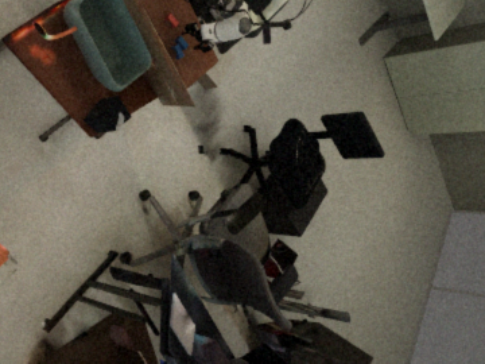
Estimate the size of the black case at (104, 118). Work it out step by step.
Actual span ~ 18.2 cm
Edges: (93, 130), (122, 101)
Span in pixels = sqrt((122 - 93)**2 + (130 - 101)**2) = 41 px
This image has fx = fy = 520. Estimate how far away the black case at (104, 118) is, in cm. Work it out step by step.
Depth = focal length * actual span / span in pixels = 520 * 18.2 / 41 = 230.8 cm
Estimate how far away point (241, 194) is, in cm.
290.2
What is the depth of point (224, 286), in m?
2.62
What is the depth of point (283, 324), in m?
2.32
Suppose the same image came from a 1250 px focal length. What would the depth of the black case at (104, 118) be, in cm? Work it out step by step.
Depth = focal length * actual span / span in pixels = 1250 * 18.2 / 41 = 554.9 cm
